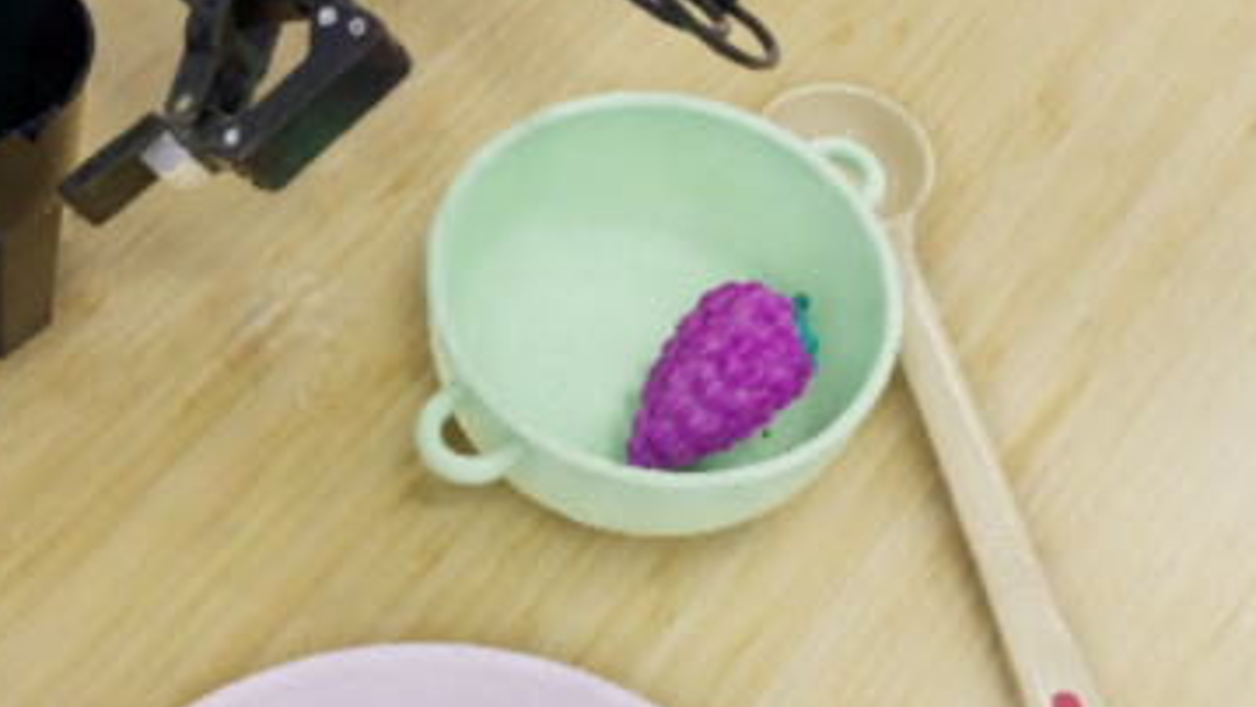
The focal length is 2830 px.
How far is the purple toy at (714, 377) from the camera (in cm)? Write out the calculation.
True size: about 4.4 cm
Endpoints: (668, 337), (769, 425)
Size in the image = sqrt((769 - 668)^2 + (425 - 337)^2) = 134 px
Depth = focal length * true size / size in the image = 2830 * 4.4 / 134 = 92.9 cm
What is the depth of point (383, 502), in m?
0.905
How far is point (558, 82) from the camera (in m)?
1.022
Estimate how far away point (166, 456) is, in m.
0.898
